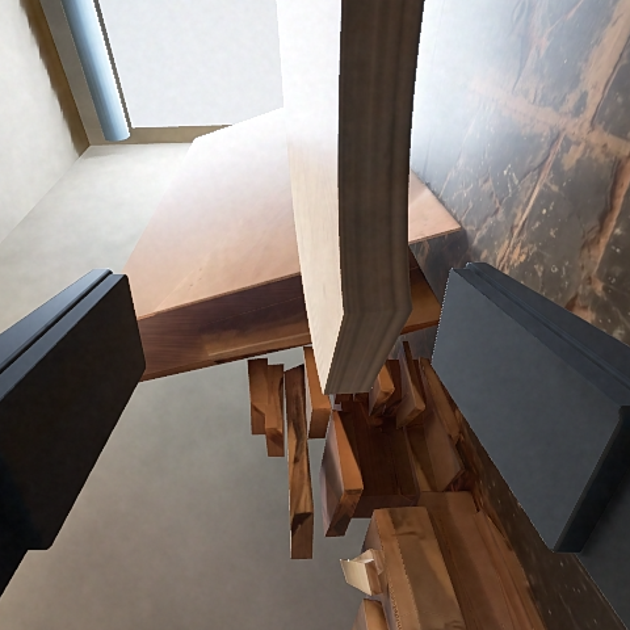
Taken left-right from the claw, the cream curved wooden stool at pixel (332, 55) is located 0.013 meters right.
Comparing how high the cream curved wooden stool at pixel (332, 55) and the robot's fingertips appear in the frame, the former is higher.
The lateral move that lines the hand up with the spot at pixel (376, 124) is 0.025 meters right.
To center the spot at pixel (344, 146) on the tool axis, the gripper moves 0.017 meters right and 0.030 meters up.
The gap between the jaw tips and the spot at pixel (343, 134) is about 0.062 meters.
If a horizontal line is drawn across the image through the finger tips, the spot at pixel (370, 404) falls below it.
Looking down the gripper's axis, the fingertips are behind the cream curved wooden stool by 0.061 meters.
